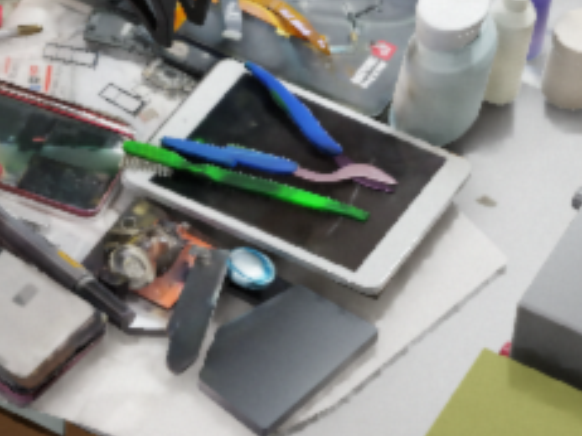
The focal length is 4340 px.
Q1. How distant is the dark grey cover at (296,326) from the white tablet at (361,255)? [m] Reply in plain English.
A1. About 0.07 m, straight-line.

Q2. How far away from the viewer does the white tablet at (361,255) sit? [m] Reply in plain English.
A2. Looks like 2.86 m.

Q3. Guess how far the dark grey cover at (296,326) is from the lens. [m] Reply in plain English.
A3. The dark grey cover at (296,326) sits about 2.84 m away.

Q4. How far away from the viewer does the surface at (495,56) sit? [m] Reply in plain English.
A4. Depth: 2.95 m.

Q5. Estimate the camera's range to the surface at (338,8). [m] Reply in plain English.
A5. It's about 3.02 m away.

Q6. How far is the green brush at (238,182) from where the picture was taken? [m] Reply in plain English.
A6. Roughly 2.89 m.

